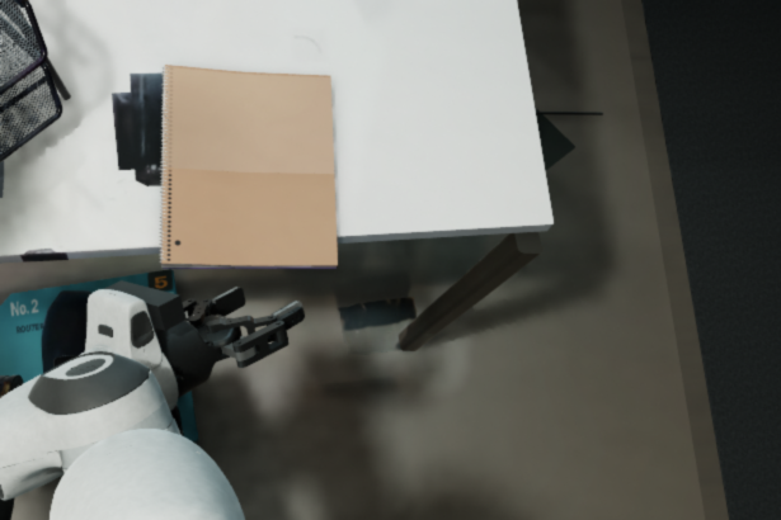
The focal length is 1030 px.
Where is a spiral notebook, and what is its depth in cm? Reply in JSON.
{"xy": [240, 184], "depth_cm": 122.6}
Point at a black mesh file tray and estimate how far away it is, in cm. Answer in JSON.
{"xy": [8, 8], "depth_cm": 103.2}
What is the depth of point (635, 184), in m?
2.217
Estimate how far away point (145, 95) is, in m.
1.244
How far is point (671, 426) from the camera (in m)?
2.066
